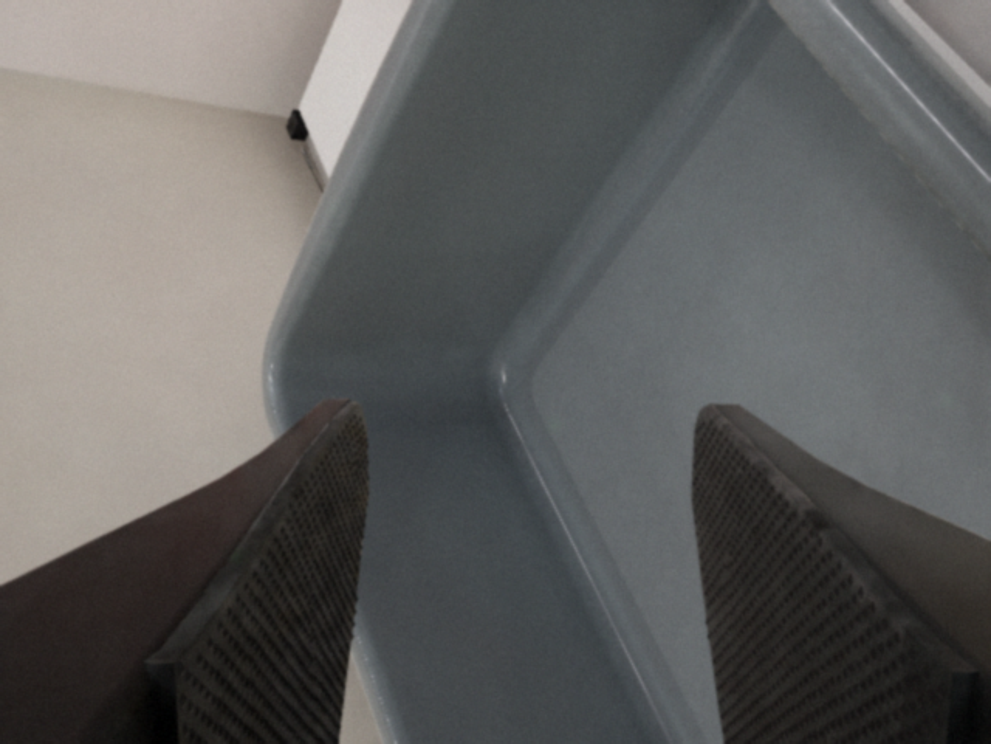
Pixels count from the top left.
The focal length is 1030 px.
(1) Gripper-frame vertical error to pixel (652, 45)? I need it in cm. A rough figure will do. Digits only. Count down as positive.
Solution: -9
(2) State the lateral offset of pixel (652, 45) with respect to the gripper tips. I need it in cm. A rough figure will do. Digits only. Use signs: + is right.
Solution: 7
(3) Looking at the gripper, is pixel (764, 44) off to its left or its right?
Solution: right
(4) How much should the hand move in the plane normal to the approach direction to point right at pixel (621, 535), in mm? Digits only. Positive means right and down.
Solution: (64, 166)
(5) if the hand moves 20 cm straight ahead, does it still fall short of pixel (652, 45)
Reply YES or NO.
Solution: YES
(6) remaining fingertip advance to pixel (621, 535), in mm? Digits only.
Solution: 396
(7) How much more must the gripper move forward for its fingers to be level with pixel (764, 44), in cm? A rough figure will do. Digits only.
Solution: 37
